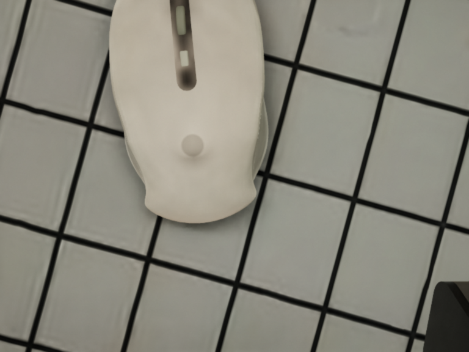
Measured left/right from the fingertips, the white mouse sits 0.8 cm left.
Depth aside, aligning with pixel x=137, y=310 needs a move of 3.4 cm left and 7.4 cm down.
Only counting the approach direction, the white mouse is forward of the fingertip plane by 9.2 cm.
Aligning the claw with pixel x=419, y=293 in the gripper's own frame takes 8.4 cm right and 6.7 cm down.
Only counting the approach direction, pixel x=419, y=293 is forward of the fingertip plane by 9.4 cm.
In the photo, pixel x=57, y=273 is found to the left of the gripper.
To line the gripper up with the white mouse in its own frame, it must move 1.2 cm up.
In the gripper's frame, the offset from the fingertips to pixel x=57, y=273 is 6.7 cm left, 5.9 cm down and 9.7 cm forward.
